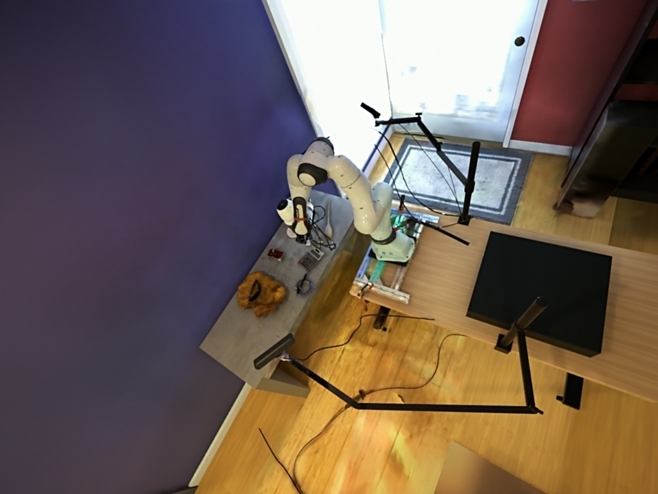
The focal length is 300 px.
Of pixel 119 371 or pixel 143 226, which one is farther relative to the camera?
pixel 119 371

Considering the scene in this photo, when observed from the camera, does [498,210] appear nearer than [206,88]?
No

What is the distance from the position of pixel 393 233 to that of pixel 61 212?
4.241 ft

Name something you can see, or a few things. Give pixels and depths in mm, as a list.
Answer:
- tall dark furniture (613, 135): 1656 mm
- grey calculator (315, 253): 1794 mm

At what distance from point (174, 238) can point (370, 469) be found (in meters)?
1.753

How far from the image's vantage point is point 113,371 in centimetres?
133.5

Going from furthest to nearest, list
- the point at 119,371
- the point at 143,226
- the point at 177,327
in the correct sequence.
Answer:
the point at 177,327, the point at 119,371, the point at 143,226

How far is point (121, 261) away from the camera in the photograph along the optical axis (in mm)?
1224

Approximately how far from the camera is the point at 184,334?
1.616m

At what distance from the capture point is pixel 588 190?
2.016 meters

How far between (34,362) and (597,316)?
6.799ft

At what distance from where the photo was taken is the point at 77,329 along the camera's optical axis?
1161 mm

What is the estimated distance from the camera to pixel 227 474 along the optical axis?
2067 millimetres

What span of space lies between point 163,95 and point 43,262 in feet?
2.377

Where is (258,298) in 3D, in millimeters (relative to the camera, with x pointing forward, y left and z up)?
(1763, 406, -299)

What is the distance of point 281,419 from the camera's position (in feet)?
7.011

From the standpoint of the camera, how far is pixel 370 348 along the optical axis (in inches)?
86.58

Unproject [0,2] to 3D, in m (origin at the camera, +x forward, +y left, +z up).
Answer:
(0.776, 0.838, 0.623)
